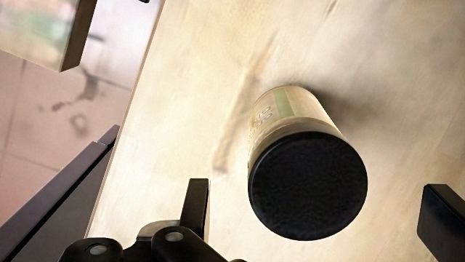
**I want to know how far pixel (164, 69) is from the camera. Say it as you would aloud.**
twenty-seven centimetres

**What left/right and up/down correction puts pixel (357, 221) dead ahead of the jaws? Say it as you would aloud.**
five centimetres to the right; seven centimetres down

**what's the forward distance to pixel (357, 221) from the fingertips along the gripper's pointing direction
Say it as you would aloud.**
eleven centimetres

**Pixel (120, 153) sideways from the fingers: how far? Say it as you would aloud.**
ten centimetres to the left

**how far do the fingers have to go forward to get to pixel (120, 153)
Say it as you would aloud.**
eleven centimetres

